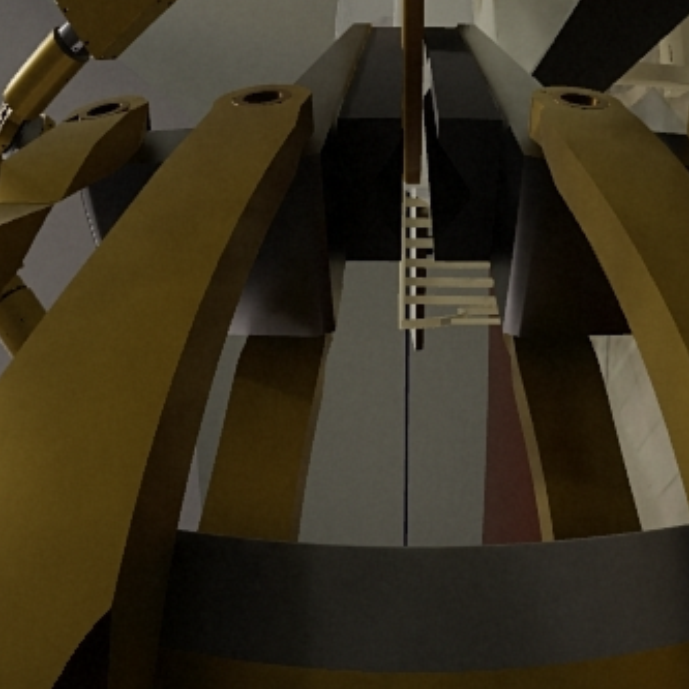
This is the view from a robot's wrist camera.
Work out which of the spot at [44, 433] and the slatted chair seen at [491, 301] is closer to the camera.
spot at [44, 433]
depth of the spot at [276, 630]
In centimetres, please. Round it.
2
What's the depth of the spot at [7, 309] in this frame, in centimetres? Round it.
66
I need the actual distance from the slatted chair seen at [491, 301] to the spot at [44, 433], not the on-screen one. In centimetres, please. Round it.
166
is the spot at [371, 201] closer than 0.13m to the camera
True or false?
true
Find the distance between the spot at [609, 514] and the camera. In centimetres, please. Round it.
4
